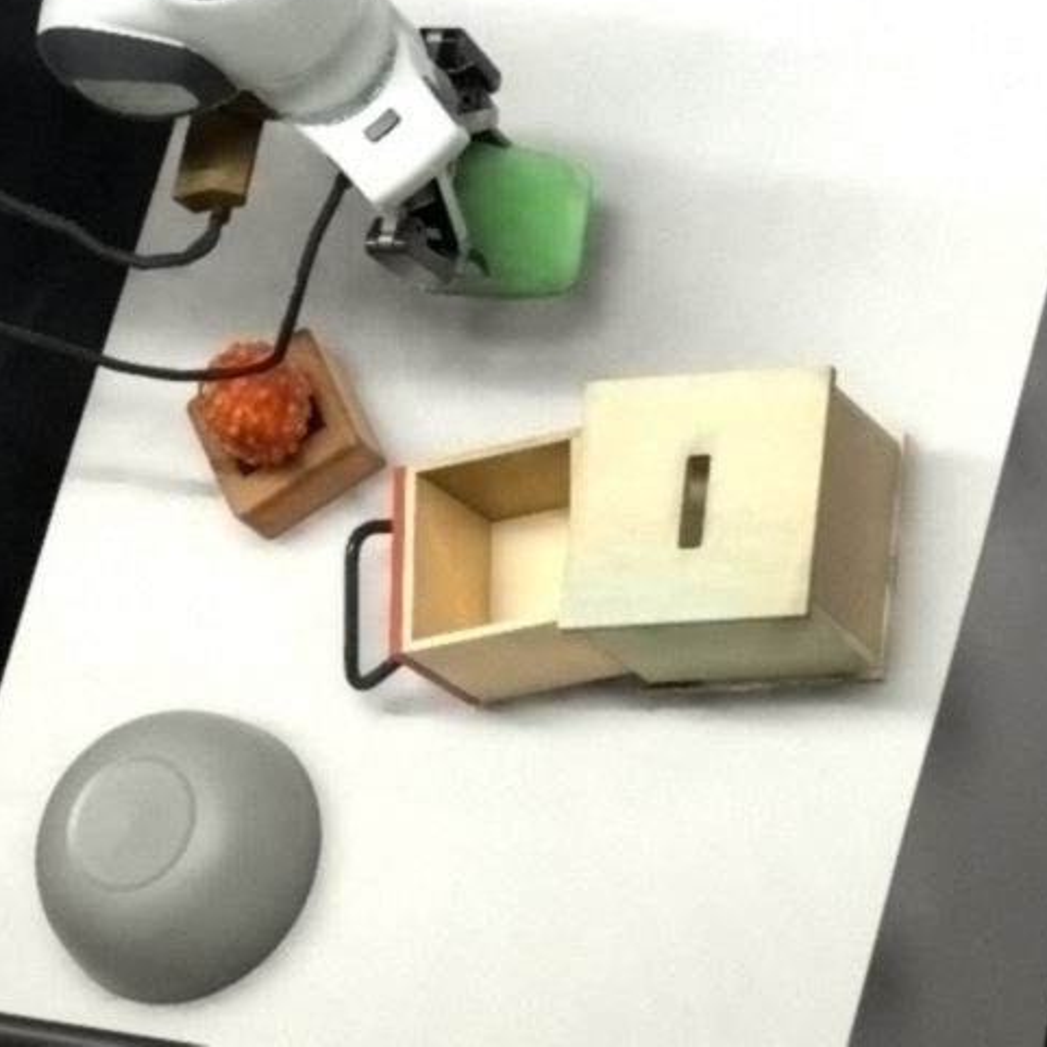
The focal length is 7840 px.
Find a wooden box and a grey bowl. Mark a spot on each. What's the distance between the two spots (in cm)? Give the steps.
Wooden box: at (741, 490), depth ≈ 426.0 cm
Grey bowl: at (146, 895), depth ≈ 435.9 cm
Gap in the image plane ≈ 40.5 cm
Depth gap = 435.9 − 426.0 = 9.9 cm
Distance = √(gap in the image plane² + depth gap²) = √(40.5² + 9.9²) = 41.7 cm
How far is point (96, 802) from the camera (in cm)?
439.8
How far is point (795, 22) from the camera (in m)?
4.51
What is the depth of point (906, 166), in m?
4.44
